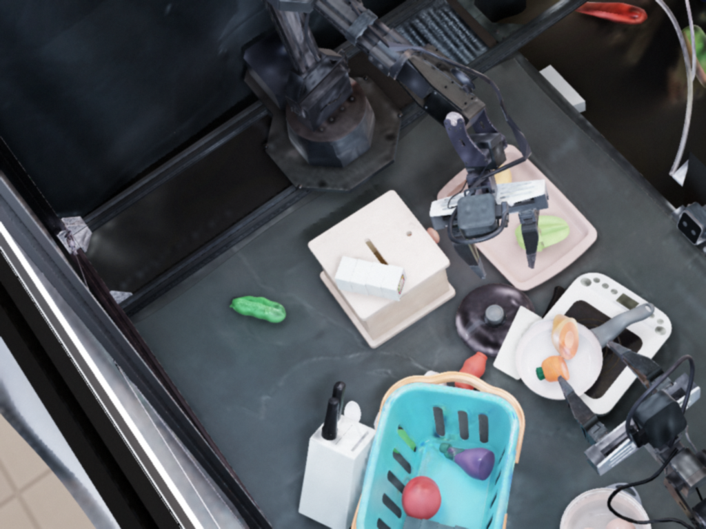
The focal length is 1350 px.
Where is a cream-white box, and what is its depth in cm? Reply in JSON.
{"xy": [373, 224], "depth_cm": 192.7}
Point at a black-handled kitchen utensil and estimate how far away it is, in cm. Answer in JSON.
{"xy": [333, 406], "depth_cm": 173.7}
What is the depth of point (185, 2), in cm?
191.5
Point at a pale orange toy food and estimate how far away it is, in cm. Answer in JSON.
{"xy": [564, 338], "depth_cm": 185.0}
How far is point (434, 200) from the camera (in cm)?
205.4
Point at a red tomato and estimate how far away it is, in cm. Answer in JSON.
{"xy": [416, 501], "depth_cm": 179.9}
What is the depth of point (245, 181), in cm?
212.5
